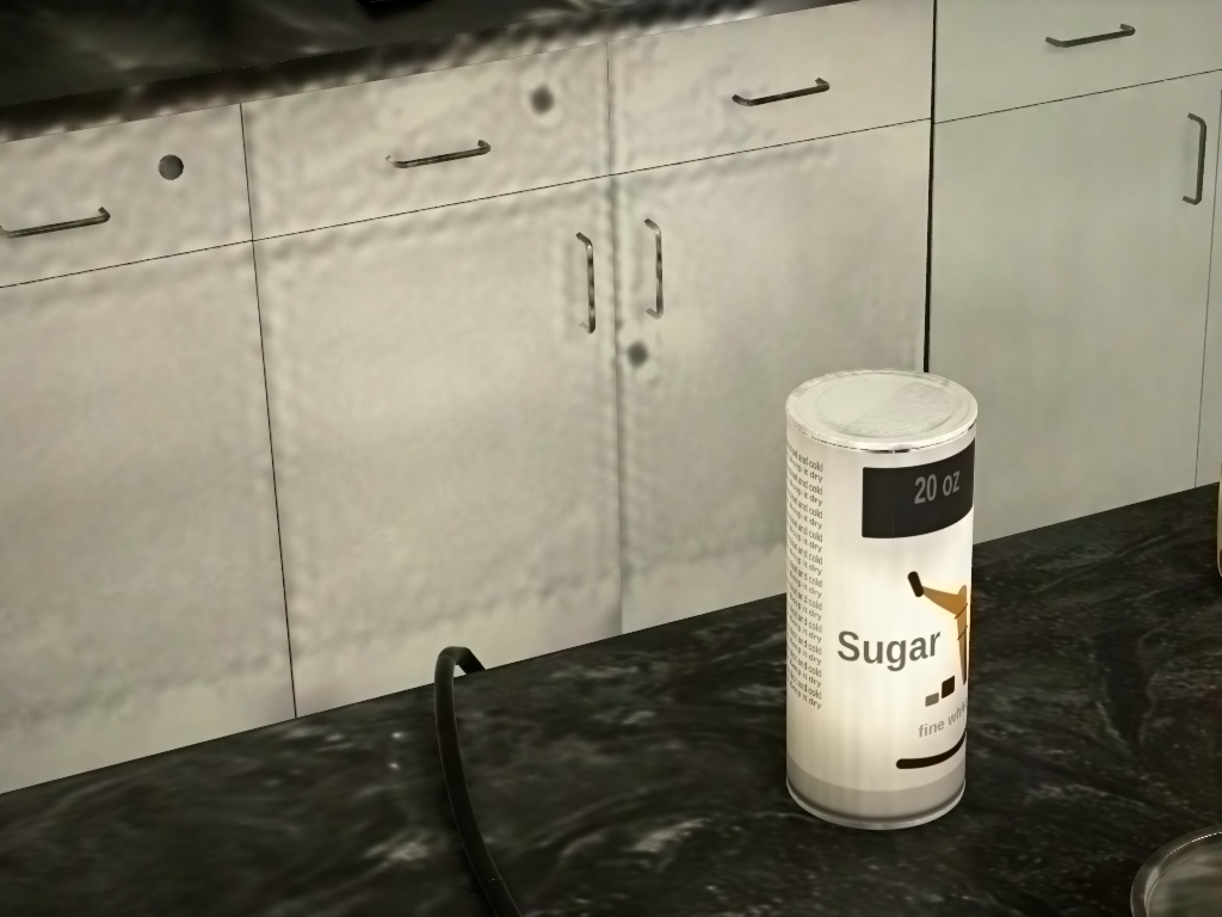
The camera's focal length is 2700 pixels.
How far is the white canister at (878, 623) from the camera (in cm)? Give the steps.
Real span ≈ 7.6 cm
Edge pixels: (786, 621), (970, 625)
Apparent span = √((970 − 786)² + (625 − 621)²) = 184 px
Distance = focal length × real span / apparent span = 2700 × 7.6 / 184 = 111.5 cm
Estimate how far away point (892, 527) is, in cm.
107.4
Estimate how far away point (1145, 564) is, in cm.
135.1
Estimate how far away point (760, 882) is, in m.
1.101
